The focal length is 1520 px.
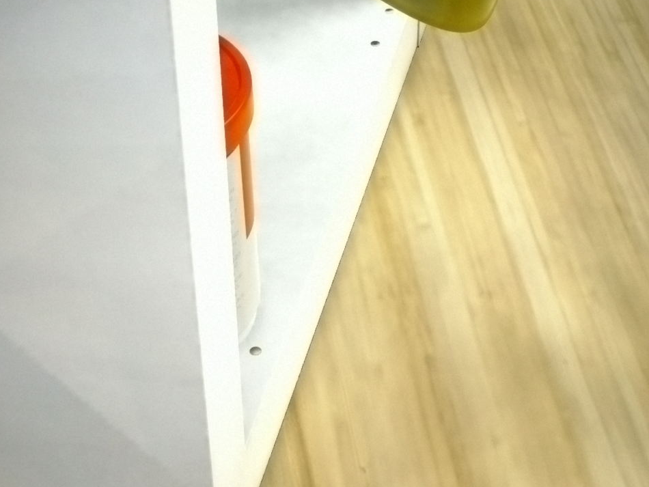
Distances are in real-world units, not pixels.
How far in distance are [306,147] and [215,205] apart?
0.796 ft

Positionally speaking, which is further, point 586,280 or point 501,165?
point 501,165

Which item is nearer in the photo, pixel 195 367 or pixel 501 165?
pixel 195 367

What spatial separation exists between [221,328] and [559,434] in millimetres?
188

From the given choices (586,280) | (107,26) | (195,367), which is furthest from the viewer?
(586,280)

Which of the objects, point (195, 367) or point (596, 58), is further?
point (596, 58)

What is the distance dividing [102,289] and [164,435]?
2.61 inches

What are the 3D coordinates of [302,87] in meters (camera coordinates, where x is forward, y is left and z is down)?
(0.747, 0.011, -0.076)

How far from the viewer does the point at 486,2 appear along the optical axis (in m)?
0.625

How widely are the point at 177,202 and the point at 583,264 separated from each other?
0.310 meters

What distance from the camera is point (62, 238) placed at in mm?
465

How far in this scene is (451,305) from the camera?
2.253ft

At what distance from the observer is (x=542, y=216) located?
73.2 cm

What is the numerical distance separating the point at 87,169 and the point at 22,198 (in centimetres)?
2.7

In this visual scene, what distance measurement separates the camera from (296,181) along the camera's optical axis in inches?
27.28

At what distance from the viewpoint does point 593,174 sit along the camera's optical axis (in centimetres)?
75.5

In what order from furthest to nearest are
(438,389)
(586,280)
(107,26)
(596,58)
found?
(596,58), (586,280), (438,389), (107,26)

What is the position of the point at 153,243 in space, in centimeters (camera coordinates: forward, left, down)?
(45.6, 5.1, 0.0)

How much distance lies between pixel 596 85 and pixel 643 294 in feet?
0.531

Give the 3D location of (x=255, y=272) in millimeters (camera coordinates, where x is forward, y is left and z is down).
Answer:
(605, 28, 12)

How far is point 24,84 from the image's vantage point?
427mm

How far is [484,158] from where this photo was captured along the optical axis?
2.512 feet

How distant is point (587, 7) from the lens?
0.867m
